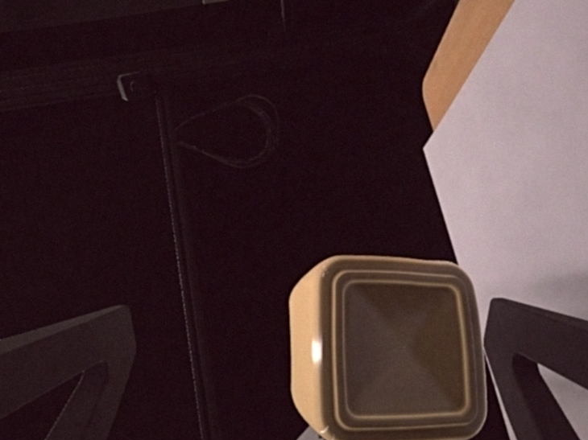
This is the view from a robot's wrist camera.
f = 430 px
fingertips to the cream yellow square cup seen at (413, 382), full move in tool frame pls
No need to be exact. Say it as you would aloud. Right: four centimetres, down: six centimetres, forward: five centimetres.
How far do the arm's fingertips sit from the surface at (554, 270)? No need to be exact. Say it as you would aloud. Thirty-four centimetres.
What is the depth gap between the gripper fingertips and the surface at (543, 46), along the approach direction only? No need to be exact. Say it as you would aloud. Twenty-seven centimetres.
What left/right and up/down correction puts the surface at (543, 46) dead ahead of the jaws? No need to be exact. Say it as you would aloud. Right: eighteen centimetres, up: seven centimetres.
